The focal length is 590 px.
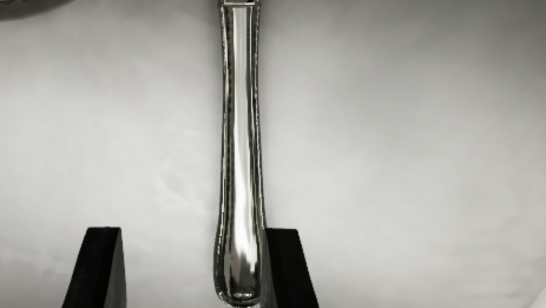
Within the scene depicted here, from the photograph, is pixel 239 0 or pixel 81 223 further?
pixel 81 223

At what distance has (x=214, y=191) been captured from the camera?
7.70 inches

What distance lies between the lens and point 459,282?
220 mm

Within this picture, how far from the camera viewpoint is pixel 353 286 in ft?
0.716

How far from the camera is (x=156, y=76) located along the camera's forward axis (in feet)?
0.575

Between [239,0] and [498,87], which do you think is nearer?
[239,0]

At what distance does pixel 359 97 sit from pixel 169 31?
0.060 metres

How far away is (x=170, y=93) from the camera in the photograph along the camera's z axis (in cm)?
17.8

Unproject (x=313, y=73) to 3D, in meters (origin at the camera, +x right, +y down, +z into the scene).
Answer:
(0.012, -0.024, 0.177)

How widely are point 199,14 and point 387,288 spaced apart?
0.393ft

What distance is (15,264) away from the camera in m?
0.207

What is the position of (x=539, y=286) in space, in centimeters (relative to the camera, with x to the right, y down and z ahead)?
(9.4, 4.7, 22.2)

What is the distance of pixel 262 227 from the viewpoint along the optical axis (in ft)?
0.635

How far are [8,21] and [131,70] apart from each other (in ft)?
0.124

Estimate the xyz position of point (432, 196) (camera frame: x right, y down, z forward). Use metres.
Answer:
(0.052, 0.014, 0.200)

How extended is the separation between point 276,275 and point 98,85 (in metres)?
0.096

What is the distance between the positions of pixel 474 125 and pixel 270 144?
6.2cm

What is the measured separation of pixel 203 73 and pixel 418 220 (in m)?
0.088

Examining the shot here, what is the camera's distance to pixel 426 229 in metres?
0.207

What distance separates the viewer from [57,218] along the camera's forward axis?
0.198 m
